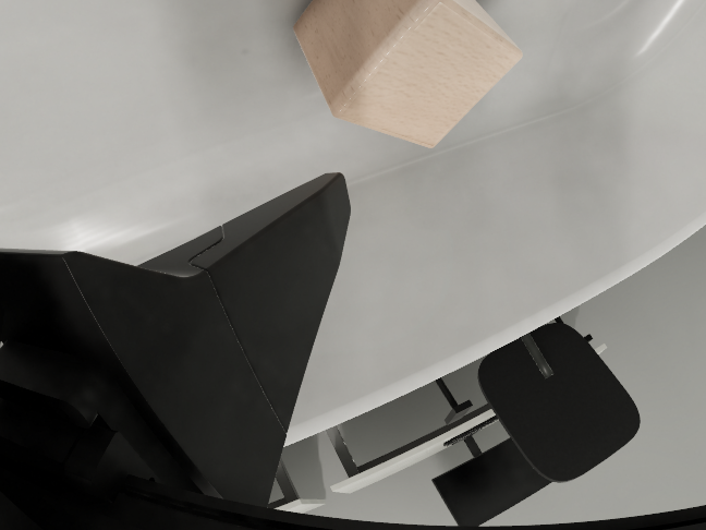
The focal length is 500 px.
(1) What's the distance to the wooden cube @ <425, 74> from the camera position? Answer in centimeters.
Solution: 13.0 cm
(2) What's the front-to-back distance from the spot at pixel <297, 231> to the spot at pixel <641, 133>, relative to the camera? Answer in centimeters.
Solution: 12.3 cm
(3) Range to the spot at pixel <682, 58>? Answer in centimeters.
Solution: 19.9 cm
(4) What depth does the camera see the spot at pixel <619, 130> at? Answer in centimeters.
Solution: 21.8 cm
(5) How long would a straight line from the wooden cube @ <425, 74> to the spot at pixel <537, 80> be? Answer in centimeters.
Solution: 11.6 cm
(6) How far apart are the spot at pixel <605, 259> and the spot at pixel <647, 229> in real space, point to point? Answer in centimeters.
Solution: 3.0 cm
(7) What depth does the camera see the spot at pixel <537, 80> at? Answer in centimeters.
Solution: 21.7 cm
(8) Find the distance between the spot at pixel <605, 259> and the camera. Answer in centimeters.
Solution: 20.9 cm
